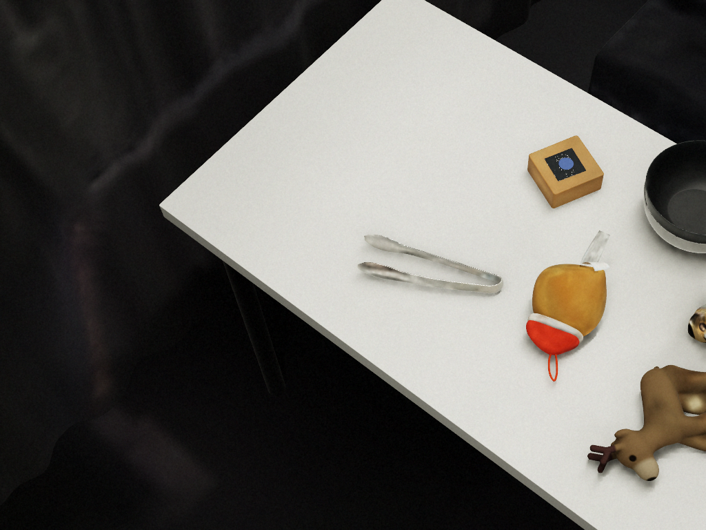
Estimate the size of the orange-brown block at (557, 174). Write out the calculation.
Physical size ≈ 9.8 cm
Endpoints: (536, 183), (594, 159)
Apparent size = √((594 − 536)² + (183 − 159)²) = 63 px
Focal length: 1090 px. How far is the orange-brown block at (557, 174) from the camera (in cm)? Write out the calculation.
Depth = focal length × physical size ÷ apparent size = 1090 × 9.8 ÷ 63 = 169.6 cm
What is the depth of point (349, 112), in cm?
185.7
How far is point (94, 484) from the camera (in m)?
2.341
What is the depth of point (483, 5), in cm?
273.0
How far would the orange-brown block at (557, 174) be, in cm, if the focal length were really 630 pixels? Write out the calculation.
Depth = focal length × physical size ÷ apparent size = 630 × 9.8 ÷ 63 = 98.0 cm
